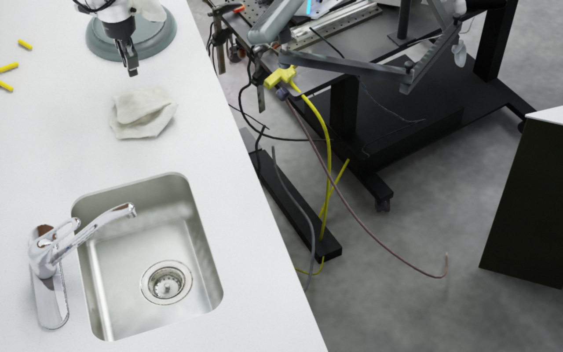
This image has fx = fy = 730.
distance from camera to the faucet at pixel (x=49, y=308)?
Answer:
1.43 metres
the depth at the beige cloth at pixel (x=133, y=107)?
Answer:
1.75 metres
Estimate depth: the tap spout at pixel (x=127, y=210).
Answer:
1.41 metres
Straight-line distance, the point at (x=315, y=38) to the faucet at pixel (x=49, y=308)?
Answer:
1.05 metres
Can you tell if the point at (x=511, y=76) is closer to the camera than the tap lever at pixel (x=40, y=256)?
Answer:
no
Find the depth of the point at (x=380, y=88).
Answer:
2.78 metres
